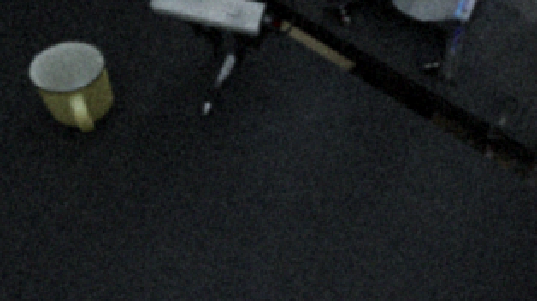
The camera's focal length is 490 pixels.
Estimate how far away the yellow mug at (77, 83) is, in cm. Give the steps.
Real span: about 12.1 cm
Edges: (51, 44), (100, 117)
Apparent span = sqrt((100 - 51)^2 + (117 - 44)^2) = 88 px
Depth = focal length * real span / apparent span = 490 * 12.1 / 88 = 67.4 cm
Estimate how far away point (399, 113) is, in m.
0.812
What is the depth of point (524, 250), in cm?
68.7
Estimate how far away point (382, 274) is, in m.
0.637
